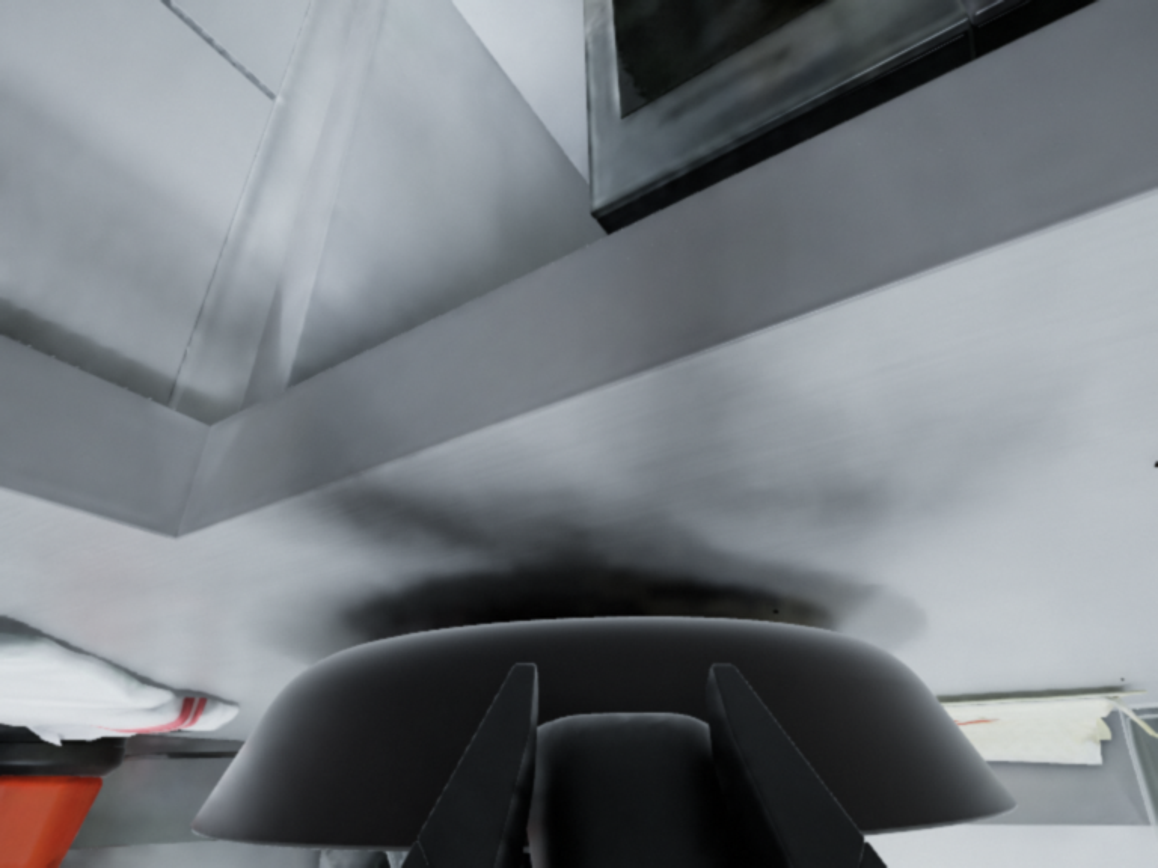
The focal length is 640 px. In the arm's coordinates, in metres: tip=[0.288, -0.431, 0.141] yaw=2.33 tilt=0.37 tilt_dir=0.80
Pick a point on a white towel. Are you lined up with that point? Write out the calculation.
White towel: pixel (104, 702)
Where the gripper would land: (621, 443)
Gap right in the picture ≈ -0.297 m
Gap up in the picture ≈ -0.296 m
Picture right, in the arm's axes = (cos(yaw), sin(yaw)) = (cos(2.33), sin(2.33)) = (-0.688, 0.725)
Picture up, in the arm's axes = (-sin(yaw), cos(yaw)) = (-0.725, -0.688)
Move = gap right * picture right + gap up * picture up = -0.297 * (-0.688, 0.725) + (-0.296) * (-0.725, -0.688) = (0.419, -0.012) m
Target = tip + move = (0.288, -0.431) + (0.419, -0.012) = (0.707, -0.443) m
Length of the move = sqrt(0.419^2 + (-0.012)^2) = 0.419 m
Lined up (within 0.02 m)? 0.419 >= 0.02, so no
